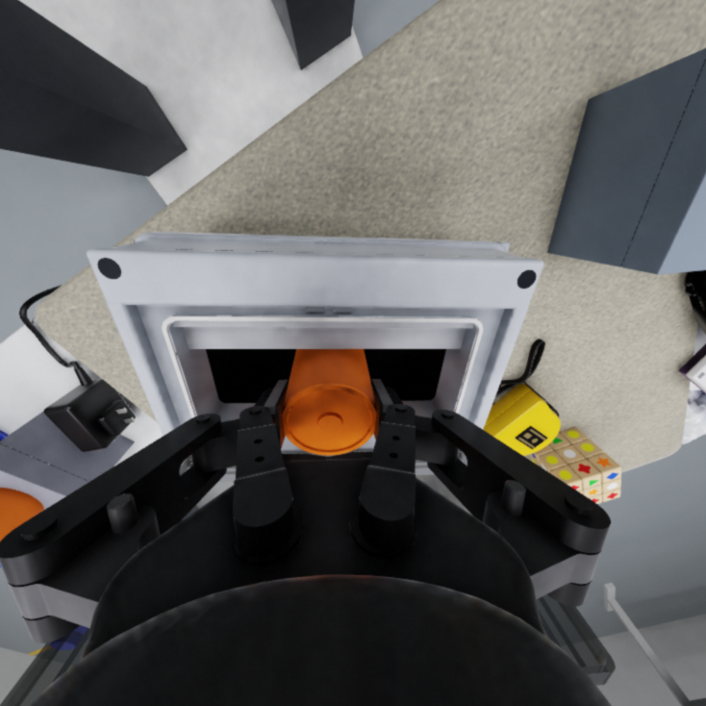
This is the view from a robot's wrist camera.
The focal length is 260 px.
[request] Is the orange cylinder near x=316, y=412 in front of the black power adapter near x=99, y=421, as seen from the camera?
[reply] yep
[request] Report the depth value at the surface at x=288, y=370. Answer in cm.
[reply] 23.9 centimeters
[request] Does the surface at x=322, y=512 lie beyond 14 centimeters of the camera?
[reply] nope
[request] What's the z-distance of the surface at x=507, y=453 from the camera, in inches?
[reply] 3.3 inches
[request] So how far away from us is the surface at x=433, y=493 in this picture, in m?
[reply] 0.069 meters
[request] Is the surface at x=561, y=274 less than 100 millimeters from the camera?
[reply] nope
